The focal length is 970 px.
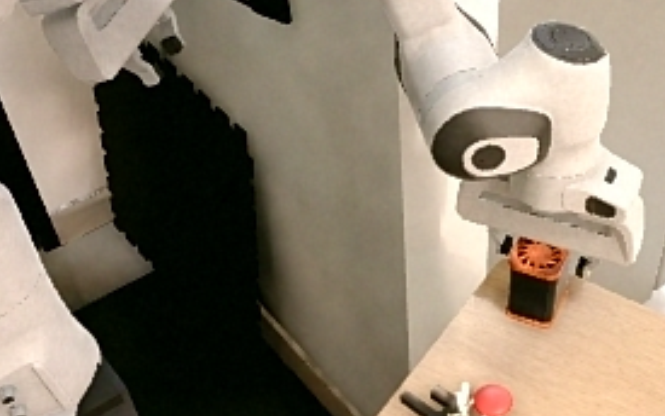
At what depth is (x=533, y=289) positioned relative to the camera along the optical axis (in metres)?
1.035

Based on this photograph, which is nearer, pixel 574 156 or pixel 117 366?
pixel 574 156

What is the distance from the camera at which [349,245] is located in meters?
1.457

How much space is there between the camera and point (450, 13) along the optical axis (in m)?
0.906

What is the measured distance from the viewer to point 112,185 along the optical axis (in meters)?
2.245

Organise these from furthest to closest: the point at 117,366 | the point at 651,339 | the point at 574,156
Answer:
the point at 117,366 > the point at 651,339 > the point at 574,156

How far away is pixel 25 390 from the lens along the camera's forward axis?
927 millimetres

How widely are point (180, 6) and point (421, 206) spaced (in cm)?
57.5

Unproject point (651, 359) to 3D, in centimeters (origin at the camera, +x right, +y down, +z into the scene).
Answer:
(35.2, 16.7, 102.6)

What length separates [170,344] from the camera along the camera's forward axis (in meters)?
2.078

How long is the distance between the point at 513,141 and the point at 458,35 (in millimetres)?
129

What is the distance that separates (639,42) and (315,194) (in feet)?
1.776

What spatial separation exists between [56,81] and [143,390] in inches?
25.67

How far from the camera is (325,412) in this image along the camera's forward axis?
1918 mm

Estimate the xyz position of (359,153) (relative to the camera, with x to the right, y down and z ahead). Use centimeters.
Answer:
(3.7, -7.1, 128.0)

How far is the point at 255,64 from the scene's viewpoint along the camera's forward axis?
1442mm
